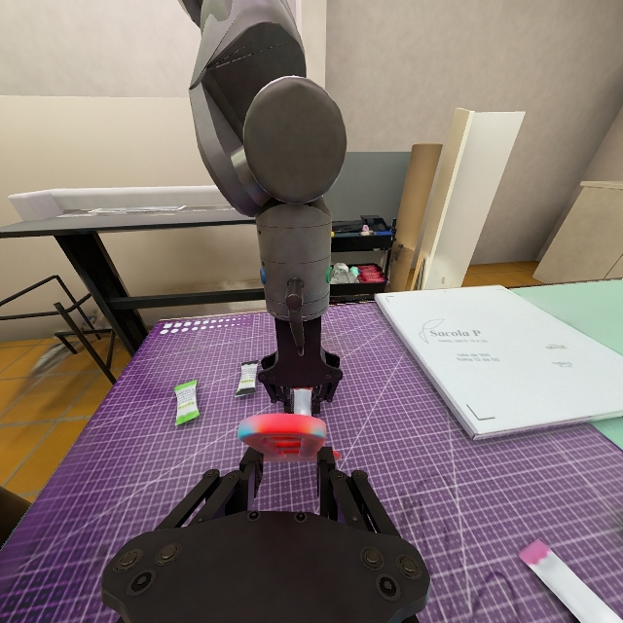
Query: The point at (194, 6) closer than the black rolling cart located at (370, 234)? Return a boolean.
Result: true
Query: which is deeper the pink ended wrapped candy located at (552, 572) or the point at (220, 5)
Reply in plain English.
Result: The more distant is the pink ended wrapped candy located at (552, 572).
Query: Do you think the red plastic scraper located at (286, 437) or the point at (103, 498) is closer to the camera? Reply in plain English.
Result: That would be the red plastic scraper located at (286, 437).
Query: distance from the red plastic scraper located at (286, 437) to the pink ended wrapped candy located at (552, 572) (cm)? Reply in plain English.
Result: The distance is about 23.9 cm.
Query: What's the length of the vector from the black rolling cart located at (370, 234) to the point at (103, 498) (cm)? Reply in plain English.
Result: Approximately 124.2 cm.
